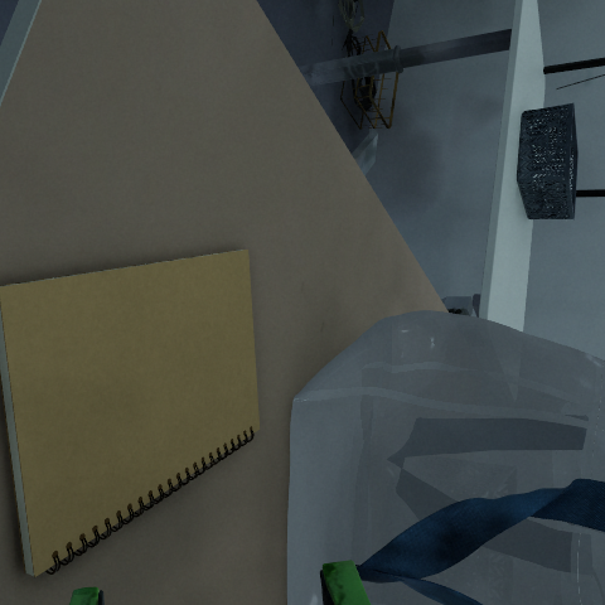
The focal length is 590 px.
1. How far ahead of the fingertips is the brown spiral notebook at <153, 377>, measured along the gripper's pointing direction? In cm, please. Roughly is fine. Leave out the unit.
20
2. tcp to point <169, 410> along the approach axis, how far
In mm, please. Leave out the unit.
210
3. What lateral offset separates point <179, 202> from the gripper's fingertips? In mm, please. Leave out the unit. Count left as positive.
+16
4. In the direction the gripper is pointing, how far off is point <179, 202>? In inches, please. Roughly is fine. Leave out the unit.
10
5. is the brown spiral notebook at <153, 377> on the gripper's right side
No
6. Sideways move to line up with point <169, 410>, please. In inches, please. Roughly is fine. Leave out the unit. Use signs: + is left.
+1
